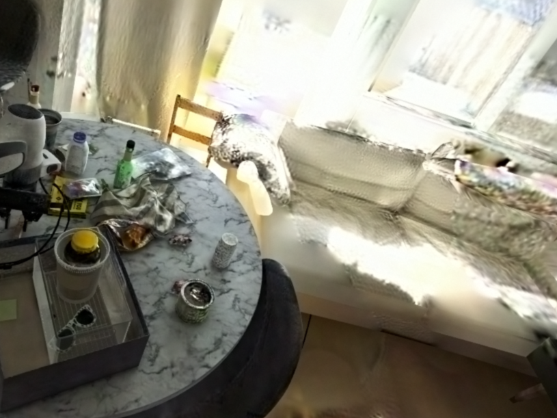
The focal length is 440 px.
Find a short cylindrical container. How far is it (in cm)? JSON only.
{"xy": [191, 297], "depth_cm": 109.2}
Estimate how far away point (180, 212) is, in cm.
134.1
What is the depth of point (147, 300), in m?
1.078
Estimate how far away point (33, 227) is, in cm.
115.4
